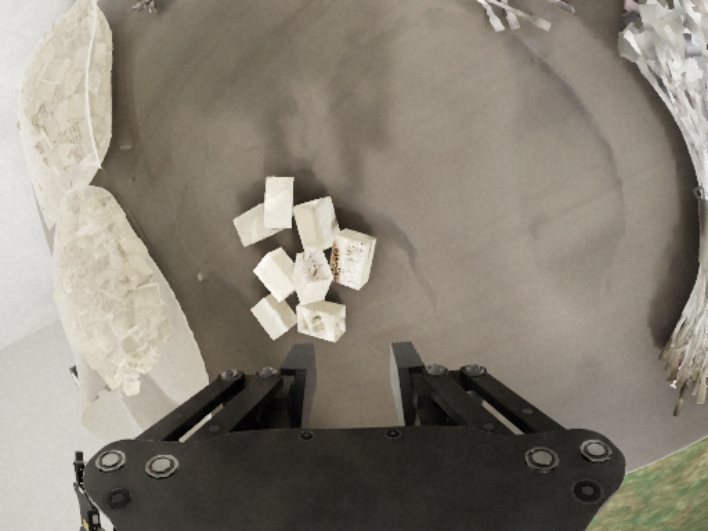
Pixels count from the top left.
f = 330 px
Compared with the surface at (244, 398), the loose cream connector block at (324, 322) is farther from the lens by 11.0 centimeters.
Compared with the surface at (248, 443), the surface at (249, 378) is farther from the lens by 3.5 centimeters.
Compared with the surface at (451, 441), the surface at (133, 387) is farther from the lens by 25.5 centimeters.
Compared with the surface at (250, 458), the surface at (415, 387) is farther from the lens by 3.3 centimeters.
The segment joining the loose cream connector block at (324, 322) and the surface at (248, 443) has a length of 12.8 centimeters.
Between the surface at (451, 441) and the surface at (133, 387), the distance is 38.9 centimeters.
